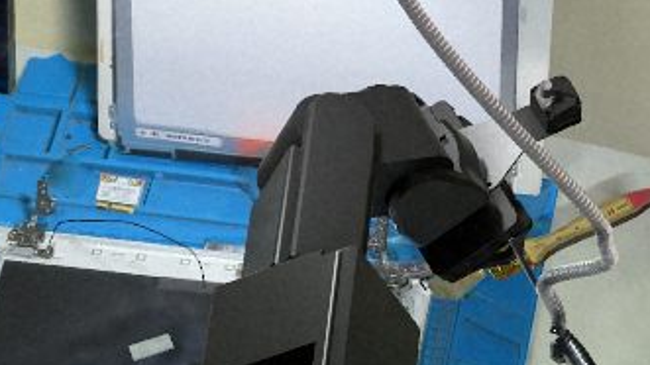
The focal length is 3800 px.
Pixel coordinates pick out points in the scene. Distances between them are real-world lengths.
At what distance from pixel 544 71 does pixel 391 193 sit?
0.235m

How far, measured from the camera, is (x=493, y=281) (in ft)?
8.230

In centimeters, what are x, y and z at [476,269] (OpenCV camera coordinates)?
(9.7, 5.6, 243.9)

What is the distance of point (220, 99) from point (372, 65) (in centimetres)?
11.0

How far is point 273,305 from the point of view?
84.73 inches

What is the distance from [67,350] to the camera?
2484 mm

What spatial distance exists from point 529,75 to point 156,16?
252 millimetres

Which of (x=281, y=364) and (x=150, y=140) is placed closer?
(x=281, y=364)

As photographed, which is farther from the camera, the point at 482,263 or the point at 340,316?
the point at 482,263

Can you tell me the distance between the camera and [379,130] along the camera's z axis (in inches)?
90.54

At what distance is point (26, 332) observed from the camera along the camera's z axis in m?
2.496

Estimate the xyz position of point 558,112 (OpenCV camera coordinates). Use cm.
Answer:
(14.6, -4.4, 237.4)

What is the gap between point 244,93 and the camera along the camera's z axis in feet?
8.373

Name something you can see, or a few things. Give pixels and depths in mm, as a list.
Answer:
- wifi card [107,191]: 2572 mm

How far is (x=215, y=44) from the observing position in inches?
99.82

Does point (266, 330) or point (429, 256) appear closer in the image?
point (266, 330)

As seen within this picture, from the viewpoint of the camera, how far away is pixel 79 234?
8.374 feet

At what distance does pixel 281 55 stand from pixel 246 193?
103 mm
